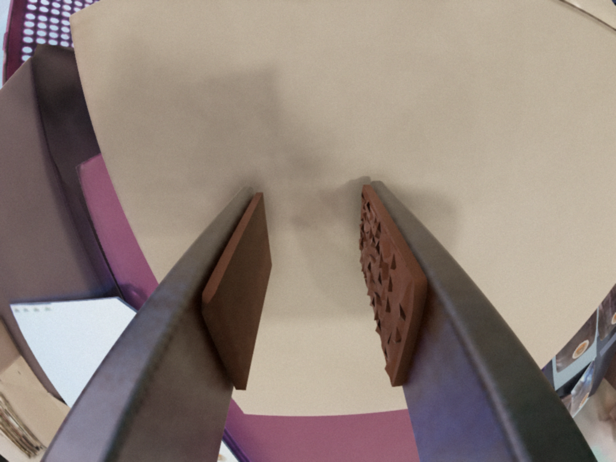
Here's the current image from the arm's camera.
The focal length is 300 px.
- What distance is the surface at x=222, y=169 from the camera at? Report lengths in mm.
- 89 millimetres.
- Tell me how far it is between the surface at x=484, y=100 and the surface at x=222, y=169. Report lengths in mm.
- 85 millimetres.
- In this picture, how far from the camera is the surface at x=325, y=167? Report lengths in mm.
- 88 millimetres.
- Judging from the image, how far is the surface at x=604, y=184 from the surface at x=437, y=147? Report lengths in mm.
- 97 millimetres.
